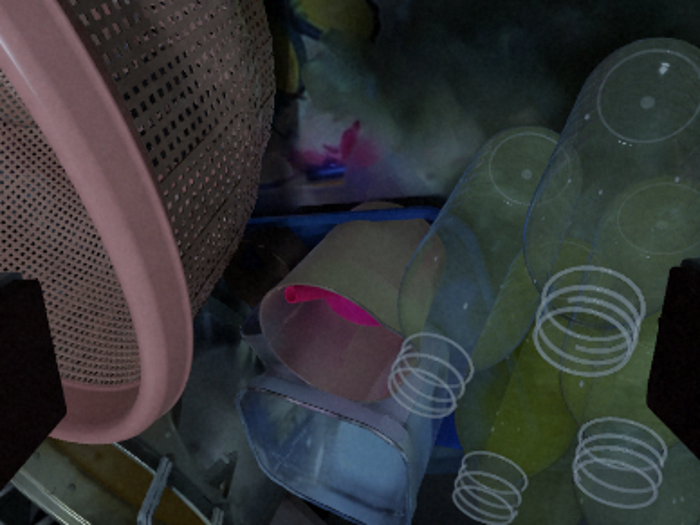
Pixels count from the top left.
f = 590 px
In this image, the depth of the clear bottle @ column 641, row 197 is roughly 193 millimeters.
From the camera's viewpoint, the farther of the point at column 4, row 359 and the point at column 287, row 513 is the point at column 287, row 513.
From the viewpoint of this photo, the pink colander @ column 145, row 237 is 202 millimeters away.
